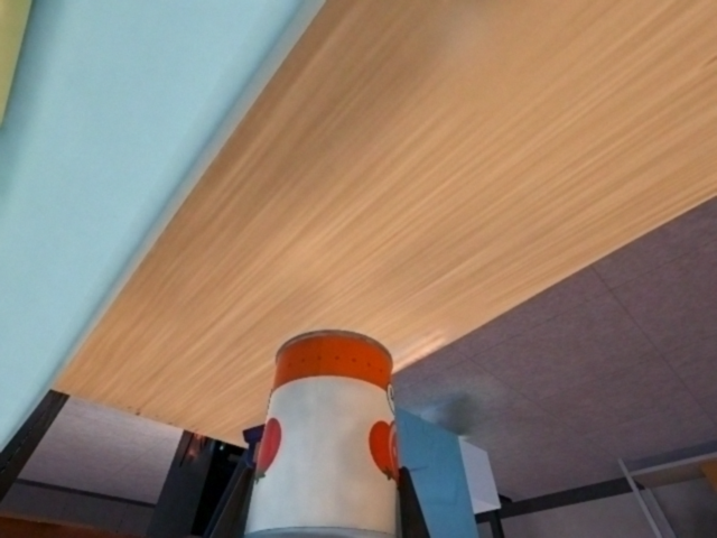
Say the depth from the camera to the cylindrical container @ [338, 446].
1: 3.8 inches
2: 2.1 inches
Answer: 1
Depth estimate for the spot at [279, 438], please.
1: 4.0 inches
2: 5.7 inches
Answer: 1
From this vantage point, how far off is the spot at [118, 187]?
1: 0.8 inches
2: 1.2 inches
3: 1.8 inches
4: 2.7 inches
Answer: 3
